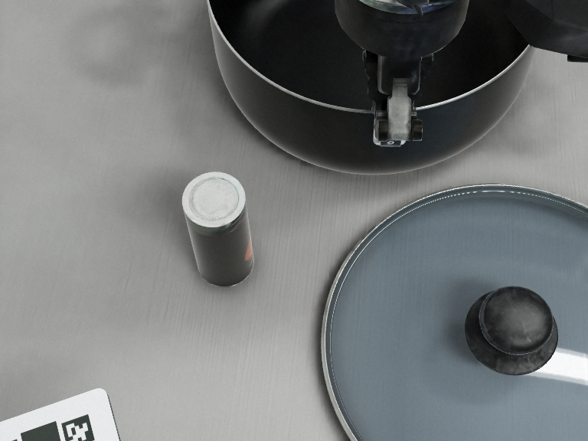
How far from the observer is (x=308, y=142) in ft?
2.30

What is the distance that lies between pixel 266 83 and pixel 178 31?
184 millimetres

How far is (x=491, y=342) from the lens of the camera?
0.63 m

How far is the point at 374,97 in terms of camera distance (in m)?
0.61

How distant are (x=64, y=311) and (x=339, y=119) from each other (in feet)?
0.77

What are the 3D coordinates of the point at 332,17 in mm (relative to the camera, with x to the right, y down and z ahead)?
(32, -165, 823)

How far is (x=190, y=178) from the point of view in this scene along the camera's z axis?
755 mm

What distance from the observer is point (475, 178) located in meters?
0.75

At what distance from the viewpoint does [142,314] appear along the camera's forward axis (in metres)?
0.70

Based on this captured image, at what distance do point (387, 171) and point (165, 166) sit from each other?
0.553 feet

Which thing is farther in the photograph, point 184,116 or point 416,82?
point 184,116

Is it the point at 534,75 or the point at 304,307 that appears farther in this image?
the point at 534,75

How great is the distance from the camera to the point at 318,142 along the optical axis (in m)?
0.70

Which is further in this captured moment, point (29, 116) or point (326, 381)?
point (29, 116)

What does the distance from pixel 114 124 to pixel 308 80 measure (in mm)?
155

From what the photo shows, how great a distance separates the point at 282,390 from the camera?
67.4 centimetres

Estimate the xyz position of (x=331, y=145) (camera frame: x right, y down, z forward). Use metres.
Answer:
(0.025, -0.052, 0.693)
